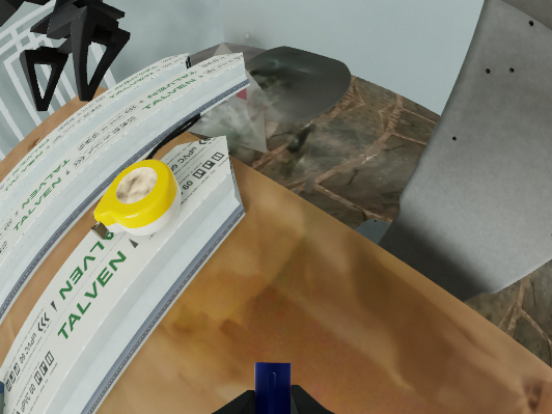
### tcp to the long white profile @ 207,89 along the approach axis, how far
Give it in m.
0.242 meters

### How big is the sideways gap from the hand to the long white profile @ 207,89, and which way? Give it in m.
0.114 meters left

